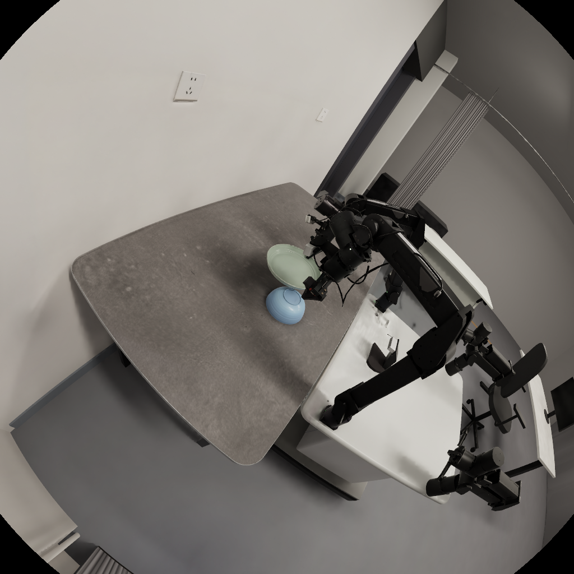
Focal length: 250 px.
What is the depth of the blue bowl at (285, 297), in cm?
80.6
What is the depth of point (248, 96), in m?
0.69
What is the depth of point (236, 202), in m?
1.10
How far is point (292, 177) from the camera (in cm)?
152.1
